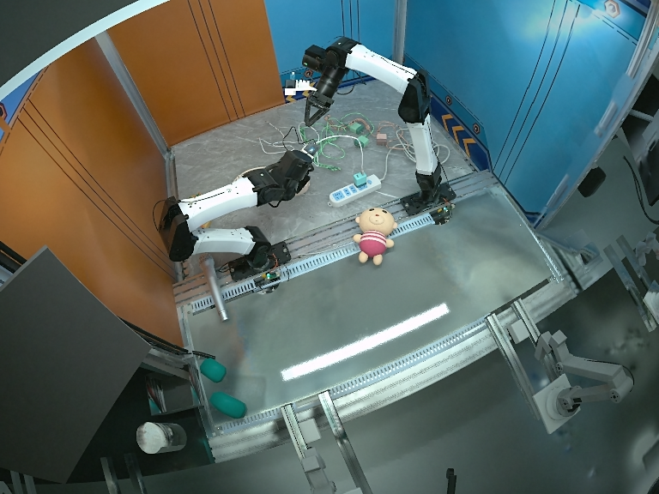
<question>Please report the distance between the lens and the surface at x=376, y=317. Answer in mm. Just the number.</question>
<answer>918</answer>
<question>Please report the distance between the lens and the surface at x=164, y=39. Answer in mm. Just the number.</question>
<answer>957</answer>
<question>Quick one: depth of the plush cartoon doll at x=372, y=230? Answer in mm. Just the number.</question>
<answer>979</answer>
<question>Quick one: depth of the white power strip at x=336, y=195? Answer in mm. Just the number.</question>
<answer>1095</answer>
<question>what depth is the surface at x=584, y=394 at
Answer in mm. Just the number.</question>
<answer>557</answer>
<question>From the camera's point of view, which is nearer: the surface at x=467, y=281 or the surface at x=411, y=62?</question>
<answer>surface at x=467, y=281</answer>
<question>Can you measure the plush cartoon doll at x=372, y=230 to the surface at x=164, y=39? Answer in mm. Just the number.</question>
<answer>1060</answer>
